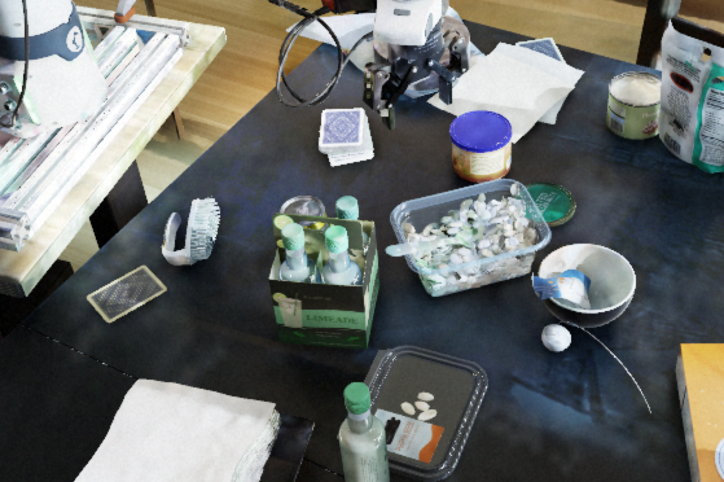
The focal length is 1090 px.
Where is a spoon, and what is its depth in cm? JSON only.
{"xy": [416, 248], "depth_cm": 135.4}
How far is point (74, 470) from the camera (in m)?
1.227
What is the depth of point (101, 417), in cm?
128.0
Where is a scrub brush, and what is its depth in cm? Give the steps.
Location: (193, 246)
Edges: (165, 226), (216, 236)
Span in the image = √((216 − 165)² + (236 − 226)²) = 52 px
Real span ≈ 7.3 cm
Distance from the camera = focal length × real span / span in the image = 1090 × 7.3 / 52 = 153.0 cm
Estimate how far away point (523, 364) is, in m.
1.301
